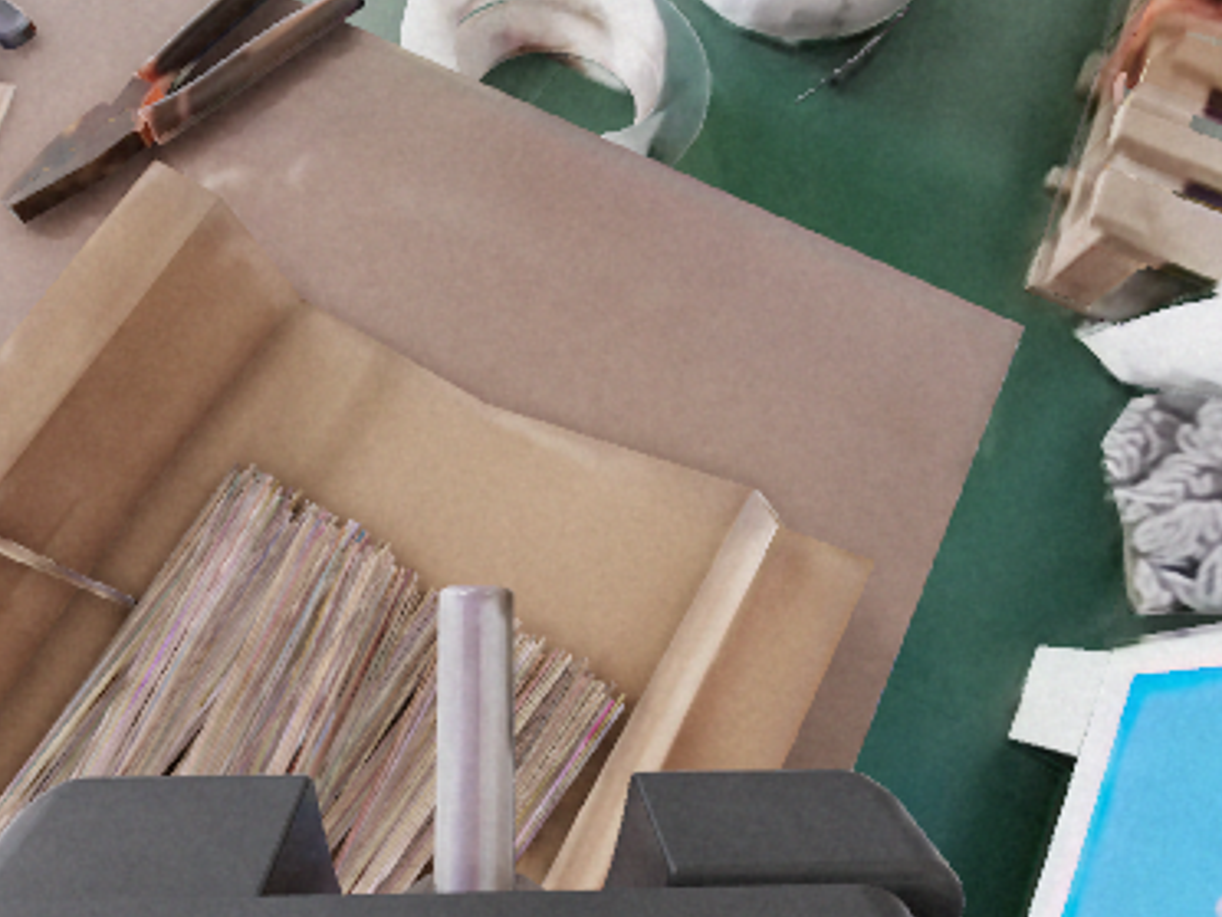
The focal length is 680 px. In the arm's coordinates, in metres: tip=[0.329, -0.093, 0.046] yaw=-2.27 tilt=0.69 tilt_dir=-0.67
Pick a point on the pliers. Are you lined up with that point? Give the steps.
Pliers: pixel (103, 139)
Spot straight below the gripper: (478, 841)
Error right in the image: about -0.170 m
Error up in the image: about 0.296 m
Image right, in the arm's axes = (cos(yaw), sin(yaw)) = (cos(-2.27), sin(-2.27)) = (-0.644, -0.765)
Image up, in the arm's axes = (-sin(yaw), cos(yaw)) = (0.765, -0.644)
Move = error right * image right + error up * image up = -0.170 * (-0.644, -0.765) + 0.296 * (0.765, -0.644) = (0.336, -0.061) m
Goal = tip + move = (0.329, -0.093) + (0.336, -0.061) = (0.665, -0.154) m
Length of the move = sqrt(0.336^2 + (-0.061)^2) = 0.341 m
Lined up (within 0.02 m)? 0.341 >= 0.02, so no
